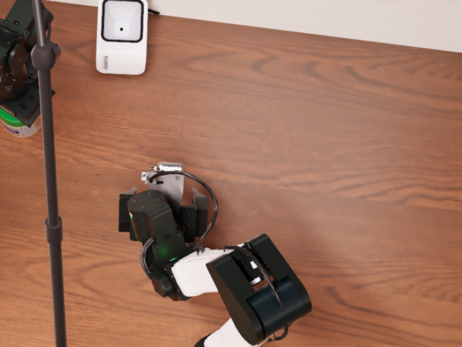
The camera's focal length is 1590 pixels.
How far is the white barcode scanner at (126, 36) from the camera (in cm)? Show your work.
Actual span ≈ 8.7 cm
Edge pixels: (96, 36), (146, 37)
Span in the image = sqrt((146 - 96)^2 + (37 - 36)^2) = 50 px
Distance = focal length * actual span / span in the image = 1590 * 8.7 / 50 = 276.7 cm
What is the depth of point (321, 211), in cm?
269.1
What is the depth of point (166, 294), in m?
2.318
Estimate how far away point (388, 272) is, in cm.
263.2
